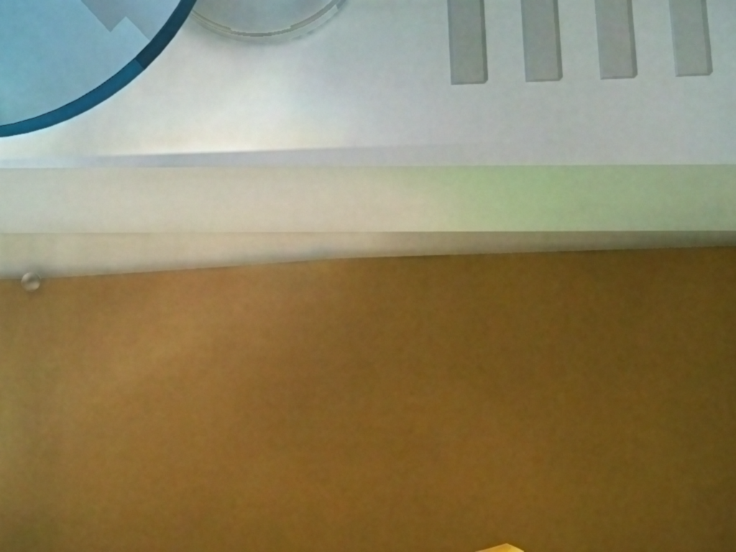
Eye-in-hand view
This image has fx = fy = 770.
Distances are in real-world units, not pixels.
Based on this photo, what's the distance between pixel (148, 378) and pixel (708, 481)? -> About 19.6cm.
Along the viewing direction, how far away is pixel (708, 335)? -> About 26.9cm.
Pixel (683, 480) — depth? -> About 26.2cm.
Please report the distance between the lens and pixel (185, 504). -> About 26.5cm.
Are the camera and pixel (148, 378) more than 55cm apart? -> No.
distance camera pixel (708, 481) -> About 26.2cm.
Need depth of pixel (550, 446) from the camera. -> About 26.5cm.
